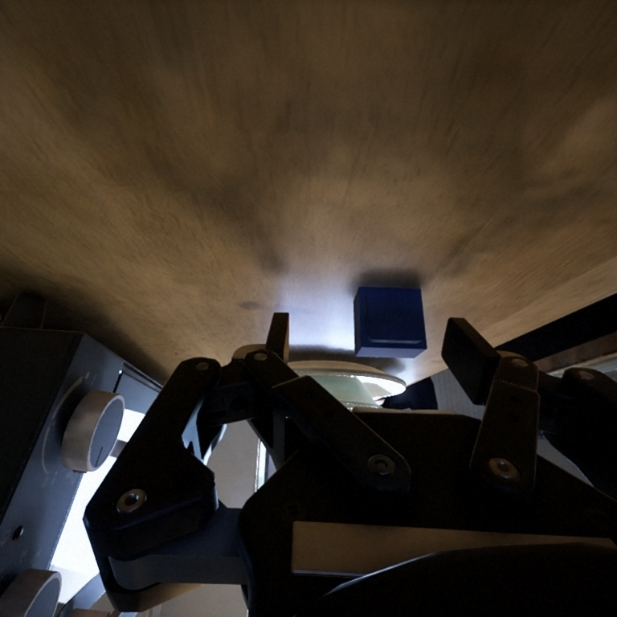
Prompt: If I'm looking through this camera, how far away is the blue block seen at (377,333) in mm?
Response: 159

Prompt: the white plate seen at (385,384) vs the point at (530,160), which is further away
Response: white plate seen at (385,384)

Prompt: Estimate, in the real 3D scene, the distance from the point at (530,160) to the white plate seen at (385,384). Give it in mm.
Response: 299

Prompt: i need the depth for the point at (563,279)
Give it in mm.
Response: 161

